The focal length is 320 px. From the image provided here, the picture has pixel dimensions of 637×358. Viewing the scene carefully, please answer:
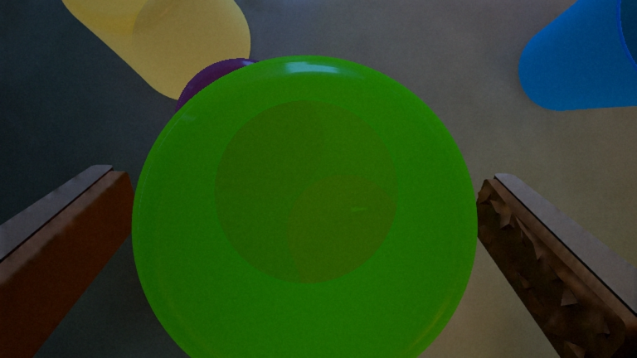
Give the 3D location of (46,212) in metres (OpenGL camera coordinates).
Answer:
(-0.043, -0.005, -0.050)

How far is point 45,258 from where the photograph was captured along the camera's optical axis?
1.76 inches

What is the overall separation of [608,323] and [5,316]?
73 mm

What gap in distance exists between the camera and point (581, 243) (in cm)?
4.8

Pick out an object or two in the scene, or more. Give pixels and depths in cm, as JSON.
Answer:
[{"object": "green plastic cup", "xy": [337, 207], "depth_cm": 4.9}]

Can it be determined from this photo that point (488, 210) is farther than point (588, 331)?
Yes

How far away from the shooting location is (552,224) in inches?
2.03

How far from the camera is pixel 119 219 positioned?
0.203 feet

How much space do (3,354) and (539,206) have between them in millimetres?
80

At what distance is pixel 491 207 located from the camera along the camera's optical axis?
6.2cm

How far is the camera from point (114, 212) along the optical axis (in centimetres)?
6.0

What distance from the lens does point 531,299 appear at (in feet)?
0.17

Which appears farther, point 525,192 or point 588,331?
point 525,192

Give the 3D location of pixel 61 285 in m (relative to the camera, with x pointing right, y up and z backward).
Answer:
(-0.038, -0.016, -0.048)

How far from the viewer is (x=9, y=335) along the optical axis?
40 millimetres
